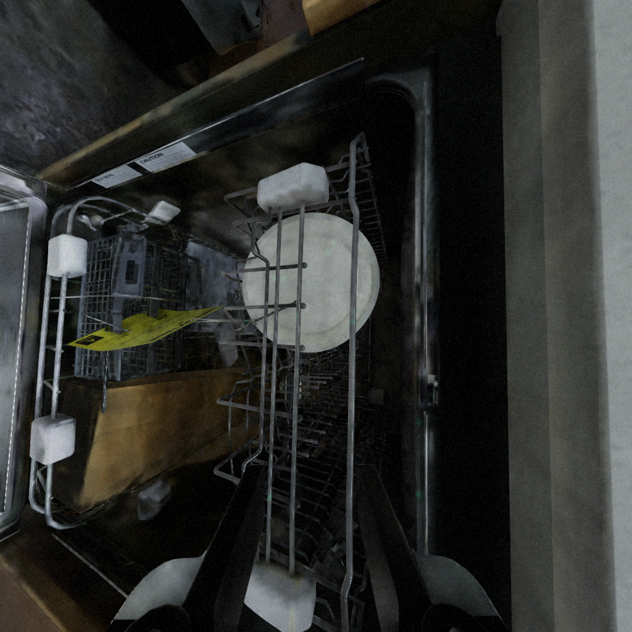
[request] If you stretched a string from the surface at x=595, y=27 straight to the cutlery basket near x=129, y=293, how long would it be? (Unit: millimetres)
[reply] 465
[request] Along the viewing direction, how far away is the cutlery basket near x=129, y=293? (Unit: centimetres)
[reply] 31.1
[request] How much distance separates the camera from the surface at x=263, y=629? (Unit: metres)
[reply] 0.225
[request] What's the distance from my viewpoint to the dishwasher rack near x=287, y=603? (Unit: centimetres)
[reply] 16.5
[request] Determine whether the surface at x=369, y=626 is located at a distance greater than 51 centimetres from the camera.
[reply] no
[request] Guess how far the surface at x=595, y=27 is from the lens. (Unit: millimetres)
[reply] 86
